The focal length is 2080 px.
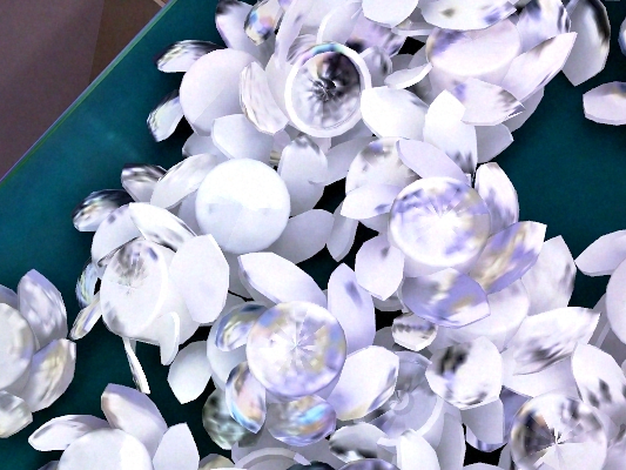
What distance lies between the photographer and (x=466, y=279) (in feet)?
1.806

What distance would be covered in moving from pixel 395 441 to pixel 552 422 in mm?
43

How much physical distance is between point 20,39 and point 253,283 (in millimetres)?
938

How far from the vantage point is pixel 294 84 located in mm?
596

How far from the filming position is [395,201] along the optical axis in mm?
560

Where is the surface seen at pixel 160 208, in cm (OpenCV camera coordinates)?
(-4.3, -0.7, 58.2)

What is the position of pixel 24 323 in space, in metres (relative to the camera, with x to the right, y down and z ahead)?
(-0.082, 0.025, 0.593)

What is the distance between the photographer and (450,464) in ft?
1.848

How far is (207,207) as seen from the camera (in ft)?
1.948

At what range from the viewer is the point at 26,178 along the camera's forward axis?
0.628 meters

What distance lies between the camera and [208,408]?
0.590m

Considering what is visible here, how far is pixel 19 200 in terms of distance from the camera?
24.63 inches

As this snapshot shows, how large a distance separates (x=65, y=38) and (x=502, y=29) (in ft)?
2.982

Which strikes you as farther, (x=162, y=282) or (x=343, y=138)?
(x=343, y=138)

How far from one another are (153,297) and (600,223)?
0.446 ft

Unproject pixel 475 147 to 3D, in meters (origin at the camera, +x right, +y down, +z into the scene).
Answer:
(0.046, -0.025, 0.590)

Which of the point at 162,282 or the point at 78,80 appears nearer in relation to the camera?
the point at 162,282

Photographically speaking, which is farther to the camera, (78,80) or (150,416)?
(78,80)

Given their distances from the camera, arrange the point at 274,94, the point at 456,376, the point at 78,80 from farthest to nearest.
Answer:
1. the point at 78,80
2. the point at 274,94
3. the point at 456,376

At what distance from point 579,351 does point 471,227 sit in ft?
0.145

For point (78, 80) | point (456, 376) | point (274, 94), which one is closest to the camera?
point (456, 376)

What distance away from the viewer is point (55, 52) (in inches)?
57.96

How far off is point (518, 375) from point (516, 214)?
0.144 ft
